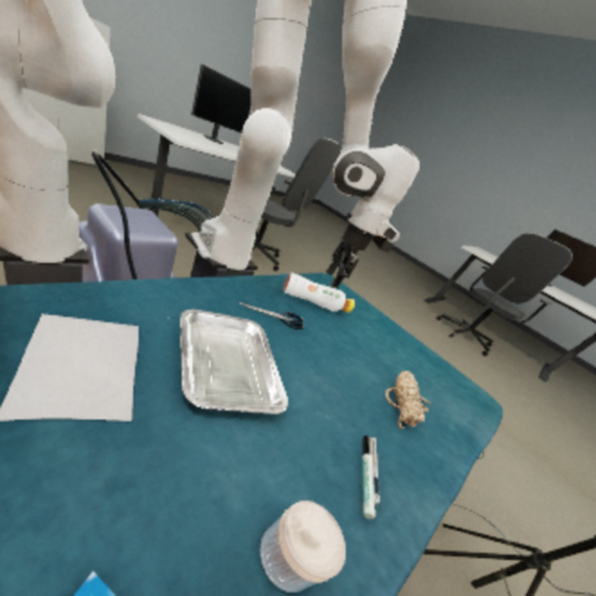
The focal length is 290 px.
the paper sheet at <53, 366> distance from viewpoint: 0.351m.
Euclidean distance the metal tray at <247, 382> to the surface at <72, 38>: 0.589m.
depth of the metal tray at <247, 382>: 0.519m.
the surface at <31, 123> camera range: 0.456m.
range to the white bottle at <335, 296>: 0.932m.
